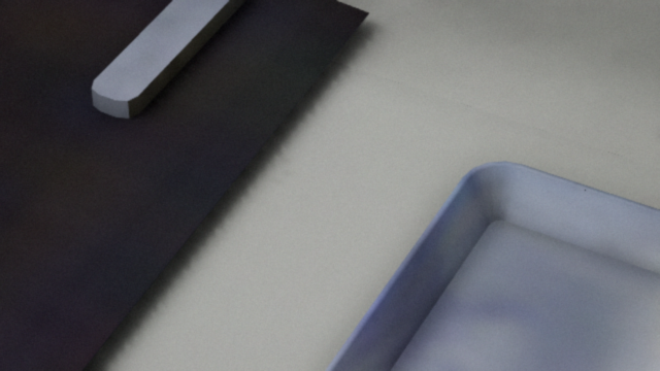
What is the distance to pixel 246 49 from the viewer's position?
614 millimetres

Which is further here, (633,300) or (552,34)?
(552,34)

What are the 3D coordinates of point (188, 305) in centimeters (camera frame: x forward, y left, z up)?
(54.0, 4.0, -3.4)

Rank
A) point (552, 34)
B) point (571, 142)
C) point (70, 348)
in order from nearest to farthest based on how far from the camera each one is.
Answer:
1. point (70, 348)
2. point (571, 142)
3. point (552, 34)

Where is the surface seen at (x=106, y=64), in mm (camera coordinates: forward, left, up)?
(609, 70, 38)

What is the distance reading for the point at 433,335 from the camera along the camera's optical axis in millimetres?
527

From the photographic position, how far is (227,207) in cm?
57.0

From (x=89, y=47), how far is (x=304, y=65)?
6.9cm

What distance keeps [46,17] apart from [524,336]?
0.659ft

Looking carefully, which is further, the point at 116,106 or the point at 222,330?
the point at 116,106

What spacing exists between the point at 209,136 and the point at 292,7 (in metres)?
0.07

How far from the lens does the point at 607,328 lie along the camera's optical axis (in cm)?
52.9

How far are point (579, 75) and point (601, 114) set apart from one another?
0.02 meters

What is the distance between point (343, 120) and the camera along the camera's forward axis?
0.60 metres

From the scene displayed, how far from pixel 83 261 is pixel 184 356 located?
0.04 metres

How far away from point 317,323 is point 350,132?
82mm

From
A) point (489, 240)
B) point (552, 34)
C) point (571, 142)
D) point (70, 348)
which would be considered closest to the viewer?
point (70, 348)

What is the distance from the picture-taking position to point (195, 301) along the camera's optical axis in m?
0.54

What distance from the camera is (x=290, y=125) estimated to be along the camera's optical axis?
0.60 meters

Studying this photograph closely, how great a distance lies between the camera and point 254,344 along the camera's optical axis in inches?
20.82

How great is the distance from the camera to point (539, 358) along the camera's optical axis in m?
0.52

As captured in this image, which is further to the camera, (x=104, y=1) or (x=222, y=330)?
(x=104, y=1)

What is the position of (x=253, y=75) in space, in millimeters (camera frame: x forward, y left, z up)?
(605, 24, 34)
